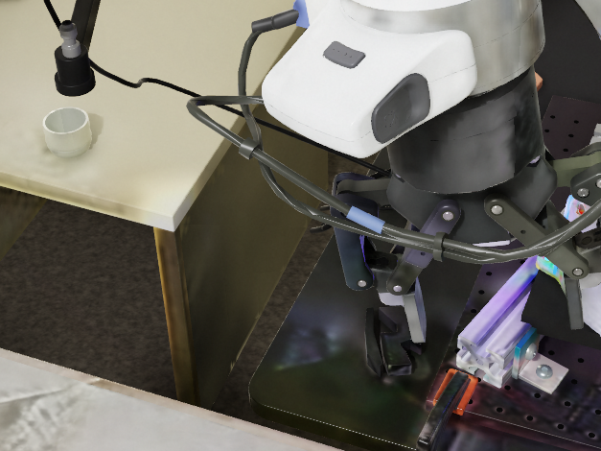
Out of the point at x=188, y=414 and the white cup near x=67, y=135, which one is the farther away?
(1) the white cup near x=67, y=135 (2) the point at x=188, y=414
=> (1) the white cup near x=67, y=135
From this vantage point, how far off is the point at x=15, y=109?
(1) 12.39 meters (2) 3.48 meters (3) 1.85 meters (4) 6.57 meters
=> (3) 1.85 meters
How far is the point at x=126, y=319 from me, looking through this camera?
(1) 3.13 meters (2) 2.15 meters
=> (2) 2.15 meters
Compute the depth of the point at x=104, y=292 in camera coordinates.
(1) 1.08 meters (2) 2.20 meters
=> (2) 2.20 meters
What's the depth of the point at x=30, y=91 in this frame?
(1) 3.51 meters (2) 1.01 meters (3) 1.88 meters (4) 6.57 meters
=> (3) 1.88 meters
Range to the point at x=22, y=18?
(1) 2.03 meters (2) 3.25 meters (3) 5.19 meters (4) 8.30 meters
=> (1) 2.03 meters
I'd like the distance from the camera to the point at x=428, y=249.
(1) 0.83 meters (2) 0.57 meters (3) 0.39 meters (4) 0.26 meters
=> (2) 0.57 meters
